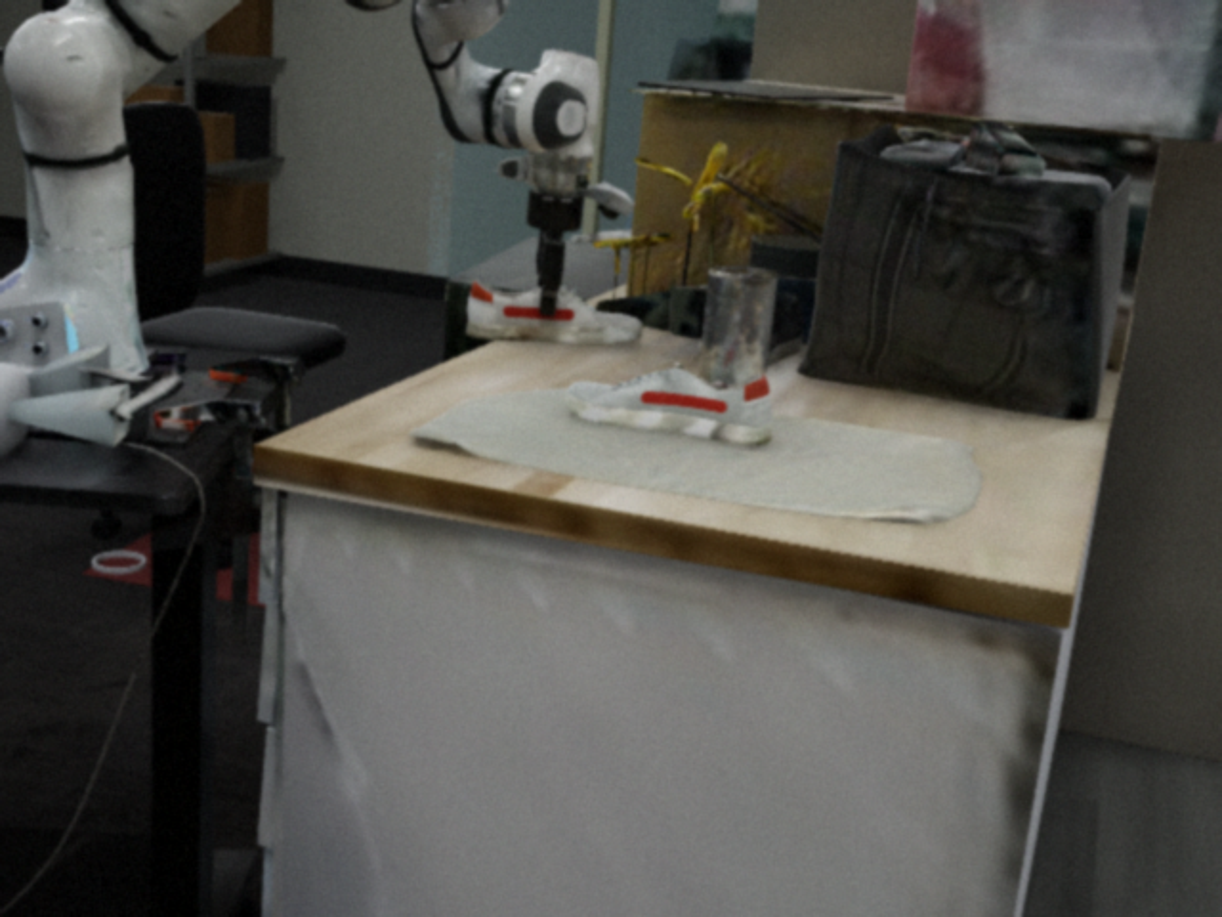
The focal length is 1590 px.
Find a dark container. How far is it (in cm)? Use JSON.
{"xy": [970, 335], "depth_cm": 198.3}
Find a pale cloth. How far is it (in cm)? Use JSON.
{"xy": [485, 426], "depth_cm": 173.2}
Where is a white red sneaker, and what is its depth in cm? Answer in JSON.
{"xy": [571, 319], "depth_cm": 217.7}
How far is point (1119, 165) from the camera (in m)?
2.223
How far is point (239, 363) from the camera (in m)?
1.883
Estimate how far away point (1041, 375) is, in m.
1.979
